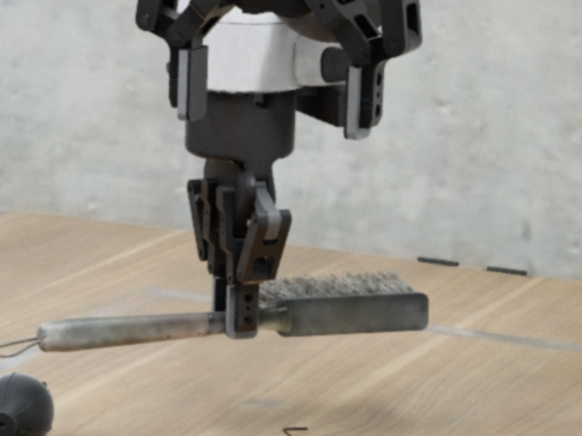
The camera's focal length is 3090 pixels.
(1) How far into the scene is the grey hand brush at <390, 297>, counting from the camera in feet?
Solution: 7.1
(2) hey which is further back, the surface at <486, 301> or the black bulb at <5, 401>
Solution: surface at <486, 301>
(3) From this vantage point, how far off is the surface at <478, 429> in feet?
Solution: 7.2
(4) Q: distance between the black bulb at <5, 401> and the grey hand brush at <390, 297> in feet?
Solution: 0.9
(5) Compare the depth of the surface at <442, 409> and the surface at <417, 165>; which is closer to the camera?
Solution: surface at <442, 409>
(6) Let me know the depth of the surface at <42, 383>. Measure in feet.
Solution: 7.0
